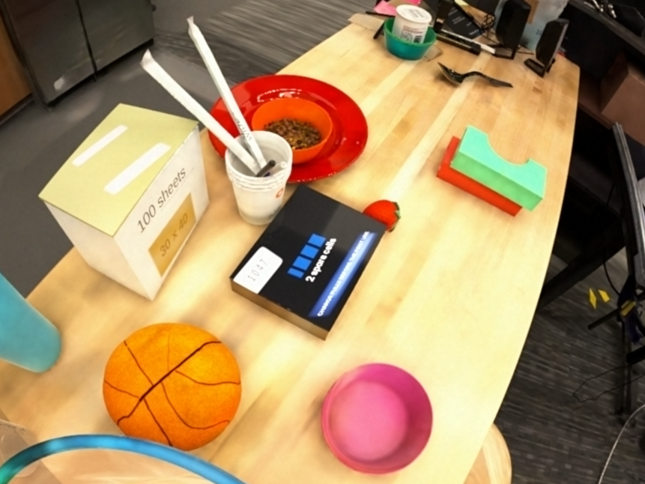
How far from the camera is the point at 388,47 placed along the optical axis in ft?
2.591

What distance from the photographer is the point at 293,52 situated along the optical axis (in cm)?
248.5

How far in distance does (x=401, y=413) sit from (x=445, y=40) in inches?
33.80

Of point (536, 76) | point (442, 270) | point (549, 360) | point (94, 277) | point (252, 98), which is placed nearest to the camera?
point (94, 277)

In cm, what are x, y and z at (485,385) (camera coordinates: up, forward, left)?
(-18.3, 44.9, -21.0)

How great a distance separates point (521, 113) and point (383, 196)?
0.450 m

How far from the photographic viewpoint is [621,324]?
1695 millimetres

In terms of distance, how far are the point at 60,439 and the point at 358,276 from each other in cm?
36.8

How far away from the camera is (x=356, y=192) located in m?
0.579

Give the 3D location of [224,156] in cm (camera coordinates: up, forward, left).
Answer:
(12.5, 54.9, 14.3)

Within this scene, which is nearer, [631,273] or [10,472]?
[10,472]

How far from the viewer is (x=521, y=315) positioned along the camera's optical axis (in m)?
0.507

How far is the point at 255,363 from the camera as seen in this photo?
43.2 cm

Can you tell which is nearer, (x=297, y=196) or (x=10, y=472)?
(x=10, y=472)

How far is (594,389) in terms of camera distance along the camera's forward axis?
148.5 cm

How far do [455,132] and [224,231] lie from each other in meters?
0.460

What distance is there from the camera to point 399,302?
49.6 cm
